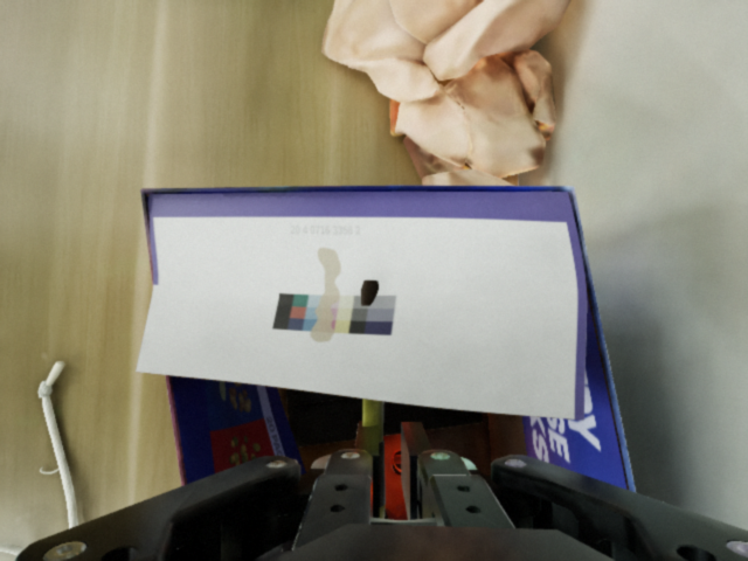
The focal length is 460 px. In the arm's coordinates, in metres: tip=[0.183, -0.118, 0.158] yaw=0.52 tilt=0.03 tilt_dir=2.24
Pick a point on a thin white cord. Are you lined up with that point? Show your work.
Thin white cord: pixel (70, 498)
Going straight down, the gripper lands at: (382, 374)
Offset right in the image ≈ -0.256 m
Offset up in the image ≈ -0.105 m
Image right, in the arm's axes = (cos(yaw), sin(yaw)) = (cos(0.52), sin(0.52)) = (0.868, 0.497)
Image up, in the arm's axes = (-sin(yaw), cos(yaw)) = (-0.497, 0.868)
Move = offset right × image right + offset up × image up = -0.256 × (0.868, 0.497) + (-0.105) × (-0.497, 0.868) = (-0.170, -0.218) m
Target = tip + move = (0.183, -0.118) + (-0.170, -0.218) = (0.013, -0.336) m
Distance to move = √((-0.170)² + (-0.218)²) = 0.276 m
Lined up (within 0.02 m)? 0.276 ≥ 0.02, so no
